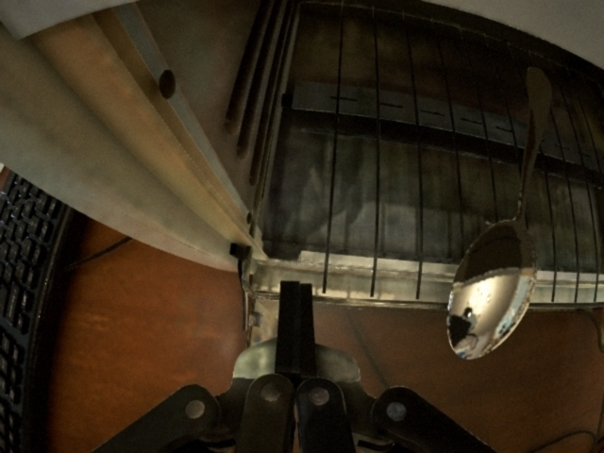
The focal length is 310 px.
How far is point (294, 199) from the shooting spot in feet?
0.590

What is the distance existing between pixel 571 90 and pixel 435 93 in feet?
0.558

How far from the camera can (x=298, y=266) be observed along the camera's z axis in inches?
6.43

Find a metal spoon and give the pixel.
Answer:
(502, 253)

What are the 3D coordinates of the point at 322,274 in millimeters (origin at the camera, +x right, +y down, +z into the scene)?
(11, 25, 164)

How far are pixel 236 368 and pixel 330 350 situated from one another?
2.8cm

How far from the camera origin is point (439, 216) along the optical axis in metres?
0.177

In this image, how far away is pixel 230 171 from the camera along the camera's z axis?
97 mm

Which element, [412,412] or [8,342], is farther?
[8,342]

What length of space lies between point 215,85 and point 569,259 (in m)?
0.246

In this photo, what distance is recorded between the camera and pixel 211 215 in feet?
0.261

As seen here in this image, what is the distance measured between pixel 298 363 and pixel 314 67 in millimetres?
198

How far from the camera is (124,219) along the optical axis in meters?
0.061

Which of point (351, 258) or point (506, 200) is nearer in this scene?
point (351, 258)

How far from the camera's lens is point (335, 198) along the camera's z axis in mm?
180

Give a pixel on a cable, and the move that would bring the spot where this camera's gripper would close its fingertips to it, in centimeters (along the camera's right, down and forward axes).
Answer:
(77, 262), offset (-16.1, -0.1, 7.2)

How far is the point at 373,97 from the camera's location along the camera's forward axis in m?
0.174

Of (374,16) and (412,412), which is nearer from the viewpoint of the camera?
(412,412)

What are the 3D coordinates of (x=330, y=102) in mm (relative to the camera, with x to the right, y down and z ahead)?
(17, -73, 173)
